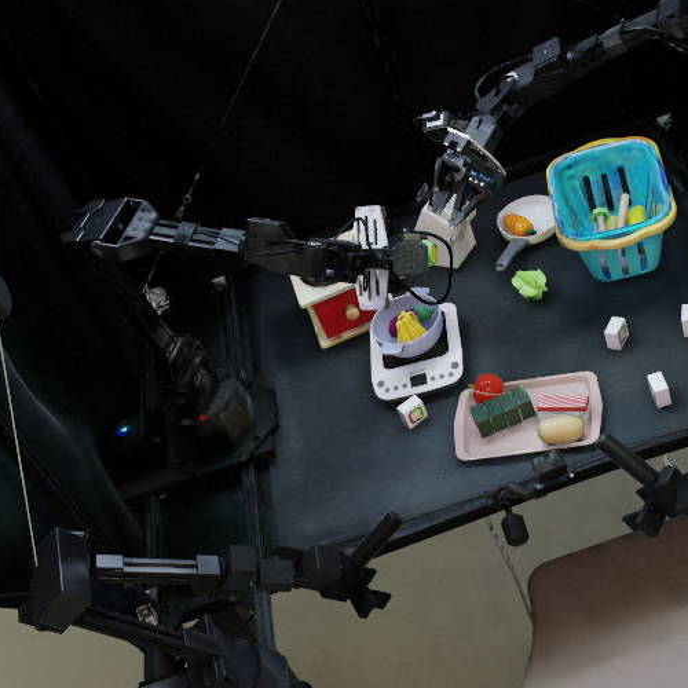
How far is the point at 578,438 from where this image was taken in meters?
1.647

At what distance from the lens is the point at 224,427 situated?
1.832m

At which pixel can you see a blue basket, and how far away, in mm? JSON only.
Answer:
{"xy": [637, 150], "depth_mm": 1929}

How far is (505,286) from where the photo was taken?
6.456ft

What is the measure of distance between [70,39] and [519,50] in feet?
2.530

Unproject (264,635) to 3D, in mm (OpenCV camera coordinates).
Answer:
(-110, 406, 1596)

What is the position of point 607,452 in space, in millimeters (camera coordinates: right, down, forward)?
(314, 129, 1340)

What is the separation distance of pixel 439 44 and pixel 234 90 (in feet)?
1.207

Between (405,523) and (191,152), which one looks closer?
(405,523)

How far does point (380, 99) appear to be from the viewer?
205.8 cm

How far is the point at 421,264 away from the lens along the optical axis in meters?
1.573

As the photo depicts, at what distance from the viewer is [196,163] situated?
6.864 ft

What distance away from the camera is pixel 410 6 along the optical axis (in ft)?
6.404

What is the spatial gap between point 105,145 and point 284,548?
0.946m

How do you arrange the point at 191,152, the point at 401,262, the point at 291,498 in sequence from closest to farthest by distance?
the point at 401,262, the point at 291,498, the point at 191,152

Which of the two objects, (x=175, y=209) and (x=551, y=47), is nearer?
(x=551, y=47)

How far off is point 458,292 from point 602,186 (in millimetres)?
312

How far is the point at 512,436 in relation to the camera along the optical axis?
5.624 ft
